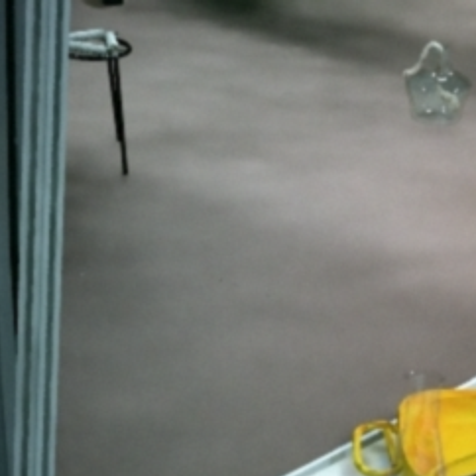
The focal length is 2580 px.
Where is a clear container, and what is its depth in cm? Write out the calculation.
Position in the image: (427, 101)
Opposite edges: (429, 43), (446, 125)
Size in pixels = sqrt((446 - 429)^2 + (125 - 43)^2) = 84 px
Actual size ≈ 9.8 cm
Distance from the camera = focal length * actual size / size in pixels = 2580 * 9.8 / 84 = 301.0 cm
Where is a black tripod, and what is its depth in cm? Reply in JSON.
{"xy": [113, 87], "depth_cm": 283.7}
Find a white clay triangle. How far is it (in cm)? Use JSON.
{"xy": [97, 34], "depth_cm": 278.8}
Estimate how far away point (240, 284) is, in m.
2.515
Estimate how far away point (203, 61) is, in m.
3.176
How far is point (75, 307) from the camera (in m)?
2.428
